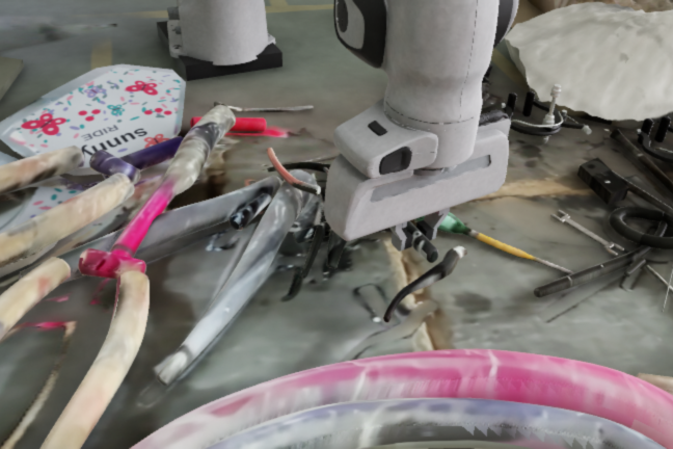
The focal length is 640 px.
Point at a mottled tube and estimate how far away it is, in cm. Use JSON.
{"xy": [188, 156], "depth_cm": 78.1}
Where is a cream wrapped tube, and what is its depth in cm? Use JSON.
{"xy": [101, 197], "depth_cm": 72.8}
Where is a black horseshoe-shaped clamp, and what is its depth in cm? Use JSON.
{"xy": [557, 123], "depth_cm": 99.0}
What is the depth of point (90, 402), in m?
0.532
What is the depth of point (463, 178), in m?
0.642
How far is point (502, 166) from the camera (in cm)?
66.5
